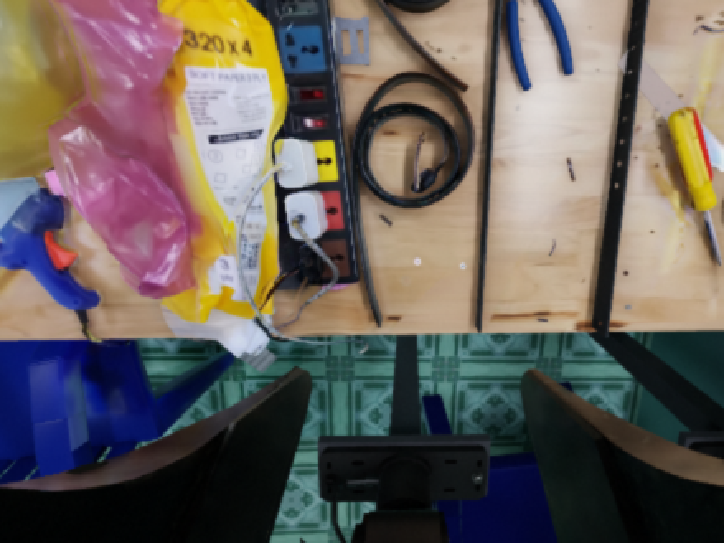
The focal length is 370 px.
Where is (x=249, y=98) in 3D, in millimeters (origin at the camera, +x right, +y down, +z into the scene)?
(-72, -125, 271)

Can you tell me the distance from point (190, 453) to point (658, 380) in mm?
749

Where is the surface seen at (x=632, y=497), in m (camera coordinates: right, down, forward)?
(0.055, 0.045, 0.068)

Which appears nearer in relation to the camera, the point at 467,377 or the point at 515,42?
the point at 515,42

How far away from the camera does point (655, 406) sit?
0.925 m

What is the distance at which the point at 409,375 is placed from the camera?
0.634m

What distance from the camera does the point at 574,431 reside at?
3.48 inches

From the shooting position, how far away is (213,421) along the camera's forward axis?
0.104m

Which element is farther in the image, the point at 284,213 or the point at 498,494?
the point at 498,494

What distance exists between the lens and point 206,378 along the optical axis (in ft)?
3.260

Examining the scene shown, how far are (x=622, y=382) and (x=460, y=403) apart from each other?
1.571 feet

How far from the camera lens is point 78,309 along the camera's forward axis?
46.0 cm

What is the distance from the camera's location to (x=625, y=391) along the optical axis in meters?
0.989

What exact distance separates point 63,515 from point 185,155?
29.1cm

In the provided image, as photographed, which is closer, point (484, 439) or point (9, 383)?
point (484, 439)

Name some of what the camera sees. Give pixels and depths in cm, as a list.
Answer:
- black leather belt (611, 245): 35.4 cm
- yellow white plastic packaging (216, 142): 28.2 cm
- blue glue gun (42, 207): 42.4 cm
- pink plastic bag (131, 136): 32.9 cm

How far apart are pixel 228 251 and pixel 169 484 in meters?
0.253

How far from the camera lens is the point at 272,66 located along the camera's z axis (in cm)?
28.2
